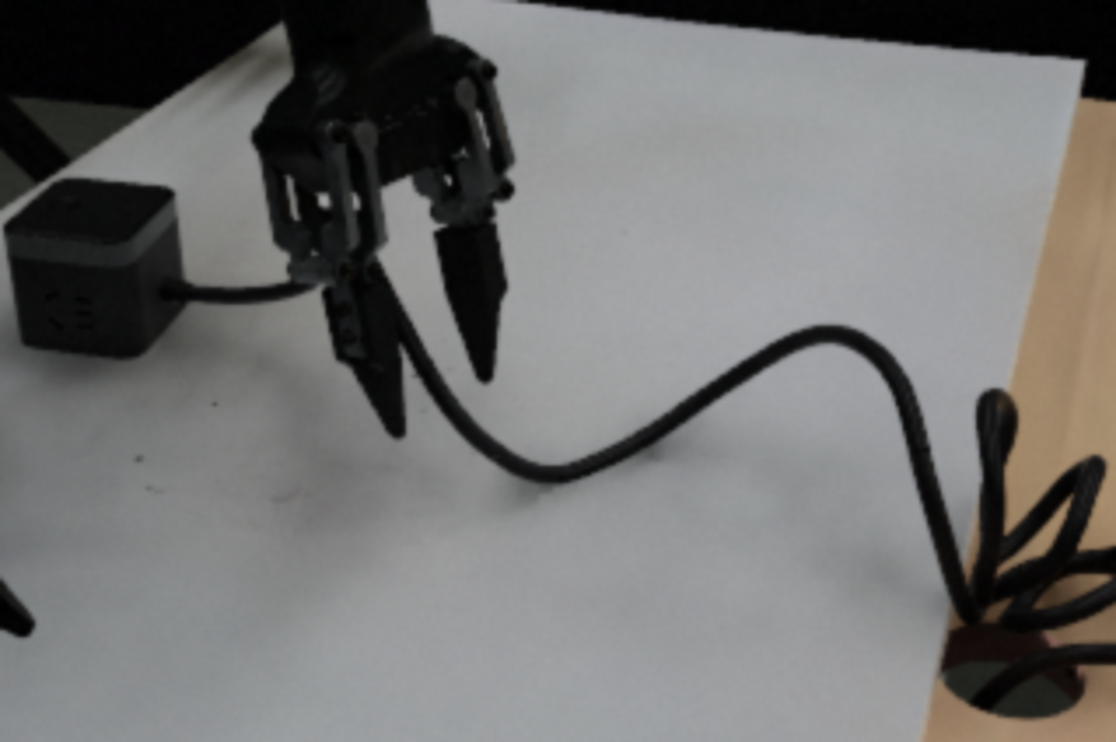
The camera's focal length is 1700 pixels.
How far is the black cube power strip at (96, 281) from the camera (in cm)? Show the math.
Real size: about 8.1 cm
Edge pixels: (96, 178), (96, 357)
Size in pixels = 357 - 178 = 179 px
Depth = focal length * real size / size in pixels = 1700 * 8.1 / 179 = 76.9 cm
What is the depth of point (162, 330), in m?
0.750
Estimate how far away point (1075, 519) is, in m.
0.555
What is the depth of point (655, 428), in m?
0.655
